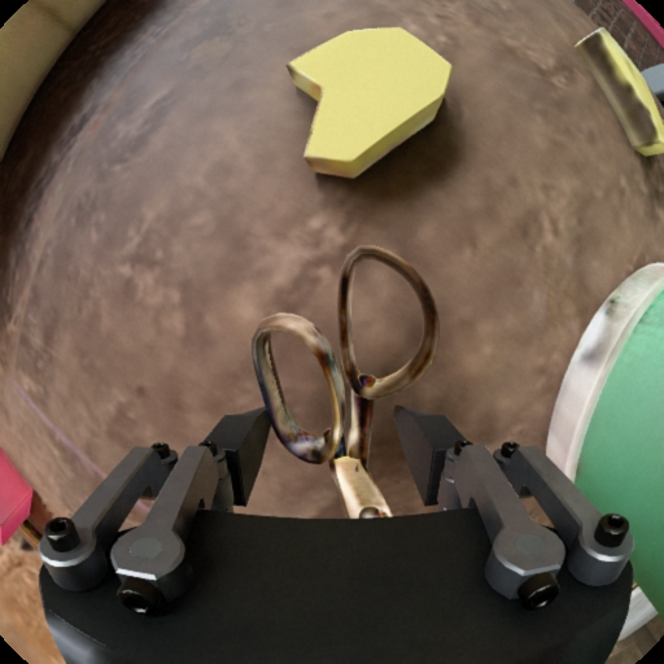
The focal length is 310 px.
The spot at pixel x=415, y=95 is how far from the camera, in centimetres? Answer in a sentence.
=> Relative to the camera, the spot at pixel x=415, y=95 sits at a depth of 11.1 cm.
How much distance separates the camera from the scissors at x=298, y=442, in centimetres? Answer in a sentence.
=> The scissors at x=298, y=442 sits 13.1 cm from the camera.
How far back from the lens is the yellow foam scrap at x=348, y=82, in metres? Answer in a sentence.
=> The yellow foam scrap at x=348, y=82 appears at a camera distance of 0.113 m.
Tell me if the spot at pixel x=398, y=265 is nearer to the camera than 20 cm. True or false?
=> True.
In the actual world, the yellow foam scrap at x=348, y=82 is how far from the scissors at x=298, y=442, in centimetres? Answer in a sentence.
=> Measured in 3D, the distance from the yellow foam scrap at x=348, y=82 to the scissors at x=298, y=442 is 16.9 cm.
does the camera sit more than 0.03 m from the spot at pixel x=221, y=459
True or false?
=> True.
